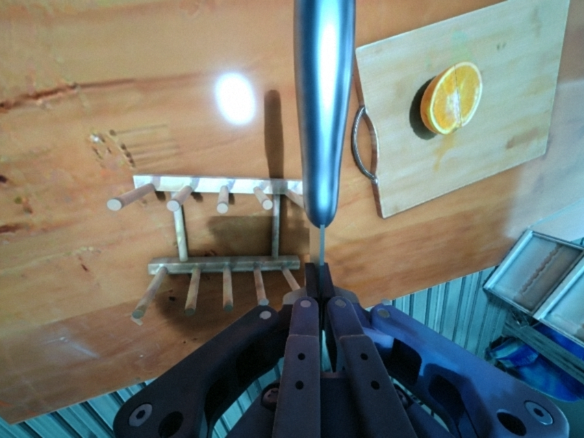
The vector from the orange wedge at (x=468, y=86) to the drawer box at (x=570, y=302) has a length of 44.3 cm.
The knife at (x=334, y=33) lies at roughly 6.9 cm from the camera.
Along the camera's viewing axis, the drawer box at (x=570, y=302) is 37.5 cm out.
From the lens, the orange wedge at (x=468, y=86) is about 26.1 cm away.
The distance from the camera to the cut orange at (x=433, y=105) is 25.7 cm.
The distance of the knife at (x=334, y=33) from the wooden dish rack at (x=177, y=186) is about 25.2 cm.
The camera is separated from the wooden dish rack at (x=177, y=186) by 26.9 cm.
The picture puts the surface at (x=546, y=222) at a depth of 46.1 cm.
